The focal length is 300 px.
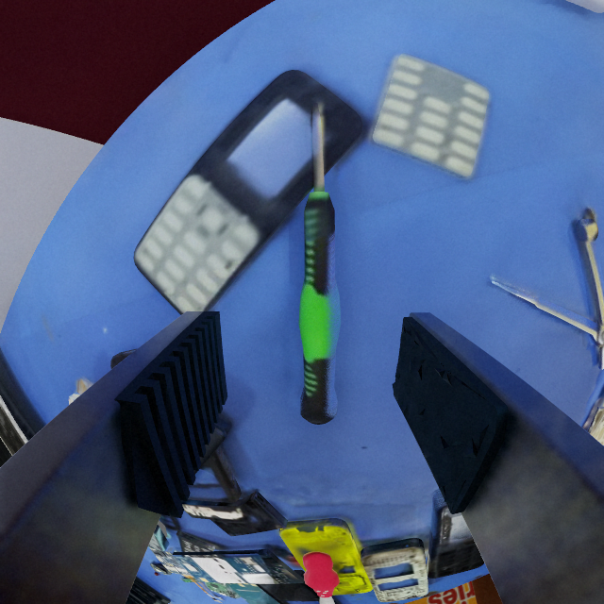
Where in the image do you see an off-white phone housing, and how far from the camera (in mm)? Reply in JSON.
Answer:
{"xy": [400, 576], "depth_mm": 147}

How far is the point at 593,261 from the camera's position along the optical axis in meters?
0.093

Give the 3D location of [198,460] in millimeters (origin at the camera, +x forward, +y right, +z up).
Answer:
(50, -20, -30)

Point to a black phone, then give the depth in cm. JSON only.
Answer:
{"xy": [244, 169], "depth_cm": 11.0}

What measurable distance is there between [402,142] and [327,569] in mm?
238

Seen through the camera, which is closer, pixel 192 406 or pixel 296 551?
pixel 192 406

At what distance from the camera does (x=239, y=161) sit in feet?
0.359

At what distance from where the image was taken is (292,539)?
0.149 meters

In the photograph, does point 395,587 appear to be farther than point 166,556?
No

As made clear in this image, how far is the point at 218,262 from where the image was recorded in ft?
0.390

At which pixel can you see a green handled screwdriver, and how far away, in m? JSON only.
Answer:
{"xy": [320, 397], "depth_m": 0.115}

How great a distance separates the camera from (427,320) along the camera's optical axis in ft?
0.211

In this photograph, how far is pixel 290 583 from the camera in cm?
16.3

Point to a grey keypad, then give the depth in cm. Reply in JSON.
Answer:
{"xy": [414, 105], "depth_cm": 9.8}

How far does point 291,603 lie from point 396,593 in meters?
0.097

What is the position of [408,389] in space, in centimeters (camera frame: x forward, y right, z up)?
(6.3, 2.4, -2.0)

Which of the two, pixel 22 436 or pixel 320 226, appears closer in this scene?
pixel 320 226

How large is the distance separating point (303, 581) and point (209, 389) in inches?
8.37

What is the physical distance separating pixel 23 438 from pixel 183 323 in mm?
235

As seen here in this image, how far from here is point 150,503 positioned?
0.032 meters

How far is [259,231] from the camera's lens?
114mm

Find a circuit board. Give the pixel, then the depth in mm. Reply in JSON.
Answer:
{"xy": [268, 563], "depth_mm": 155}
